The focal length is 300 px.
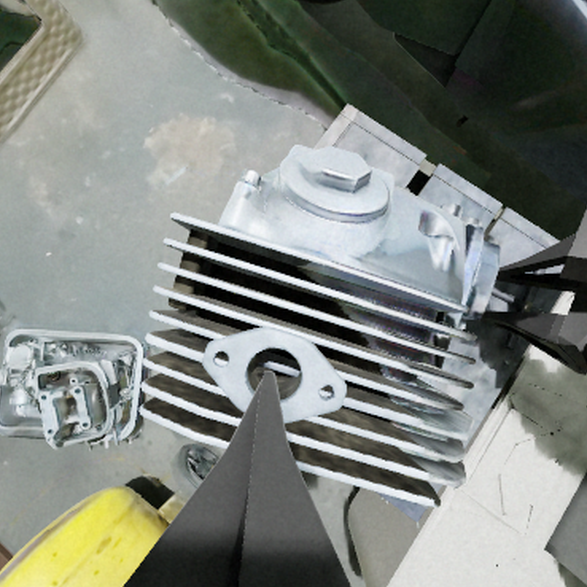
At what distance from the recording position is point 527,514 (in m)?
0.32

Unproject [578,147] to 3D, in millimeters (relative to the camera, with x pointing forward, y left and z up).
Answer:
(362, -340, 170)

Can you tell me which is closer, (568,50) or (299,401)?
(299,401)

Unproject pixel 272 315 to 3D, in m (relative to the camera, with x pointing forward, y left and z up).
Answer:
(0.150, 0.011, -0.013)

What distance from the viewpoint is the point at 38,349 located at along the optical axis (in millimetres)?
538

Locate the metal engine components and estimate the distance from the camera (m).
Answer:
(21, 360), 0.517 m

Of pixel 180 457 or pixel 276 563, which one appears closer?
pixel 276 563

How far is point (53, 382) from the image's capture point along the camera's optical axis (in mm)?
503

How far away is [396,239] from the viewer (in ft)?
0.45

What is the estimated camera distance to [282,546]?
0.149 feet

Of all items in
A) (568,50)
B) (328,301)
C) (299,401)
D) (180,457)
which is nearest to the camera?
(299,401)

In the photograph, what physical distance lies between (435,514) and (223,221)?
1.291 ft

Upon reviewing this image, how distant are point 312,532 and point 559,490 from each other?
45.7 cm

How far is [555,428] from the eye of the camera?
0.34 metres

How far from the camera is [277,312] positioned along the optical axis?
0.493ft

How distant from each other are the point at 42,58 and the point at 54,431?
2.491 ft

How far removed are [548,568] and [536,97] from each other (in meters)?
0.54

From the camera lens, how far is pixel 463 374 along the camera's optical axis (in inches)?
10.33
